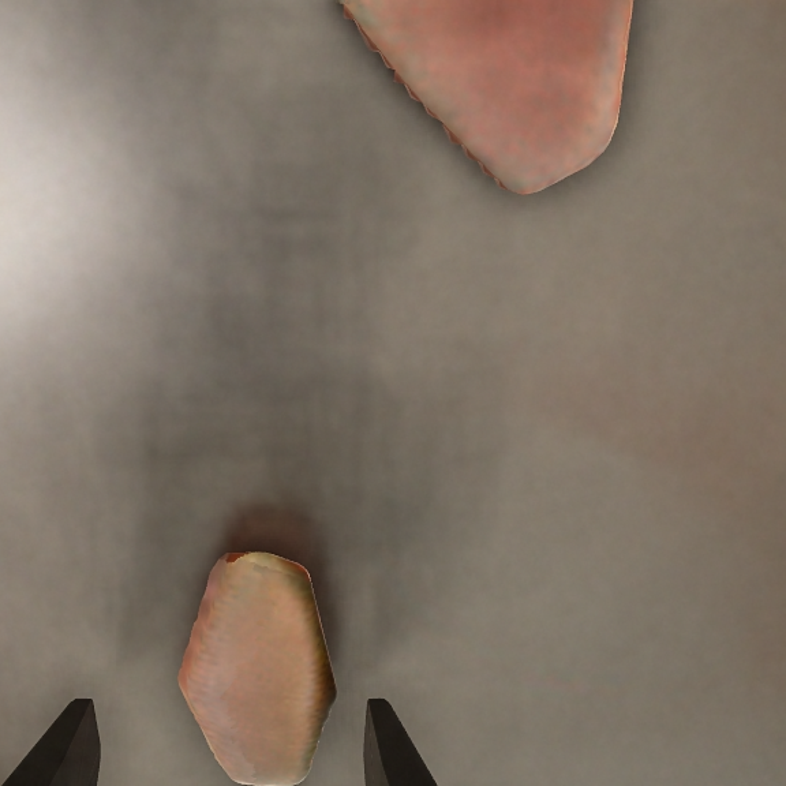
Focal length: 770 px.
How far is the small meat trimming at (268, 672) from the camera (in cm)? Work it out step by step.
Physical size ~ 2.7 cm
Opposite edges: (187, 646), (336, 694)
Apparent size = sqrt((336 - 187)**2 + (694 - 646)**2) = 157 px
Distance = focal length * physical size / apparent size = 770 * 2.7 / 157 = 13.2 cm
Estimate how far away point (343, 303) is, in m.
0.103
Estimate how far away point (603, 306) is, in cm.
10.3
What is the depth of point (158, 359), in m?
0.107
